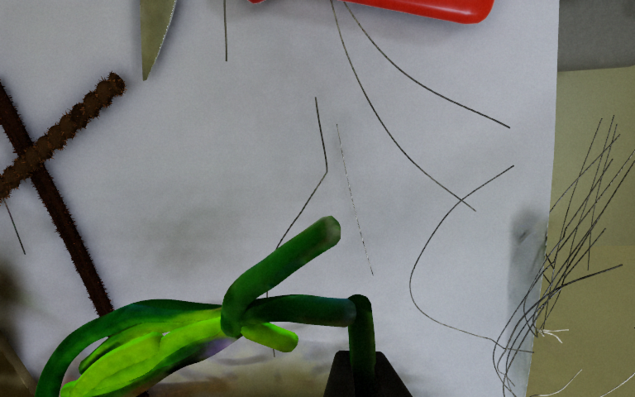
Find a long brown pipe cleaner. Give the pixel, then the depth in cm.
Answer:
[52, 206], 22.6 cm

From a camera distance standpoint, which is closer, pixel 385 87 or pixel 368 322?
pixel 368 322

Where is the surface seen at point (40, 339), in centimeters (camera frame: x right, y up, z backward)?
(-16.3, -8.3, -27.9)

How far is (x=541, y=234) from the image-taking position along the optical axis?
0.790 feet

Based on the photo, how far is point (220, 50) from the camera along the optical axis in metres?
0.197

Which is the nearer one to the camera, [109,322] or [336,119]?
[109,322]

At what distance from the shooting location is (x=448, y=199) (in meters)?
0.231

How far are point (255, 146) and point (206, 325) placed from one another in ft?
0.329

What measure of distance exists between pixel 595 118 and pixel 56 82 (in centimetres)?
98.2

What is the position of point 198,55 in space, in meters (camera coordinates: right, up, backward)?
(-0.050, 0.060, -0.199)

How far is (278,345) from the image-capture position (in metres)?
0.124

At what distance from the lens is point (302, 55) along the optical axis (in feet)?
0.651

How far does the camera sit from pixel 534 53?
0.197 meters

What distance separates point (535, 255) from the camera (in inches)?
9.74

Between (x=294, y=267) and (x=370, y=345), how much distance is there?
0.029 metres

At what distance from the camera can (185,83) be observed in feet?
0.671

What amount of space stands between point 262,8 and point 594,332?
2.920ft

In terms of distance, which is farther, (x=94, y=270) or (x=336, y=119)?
(x=94, y=270)
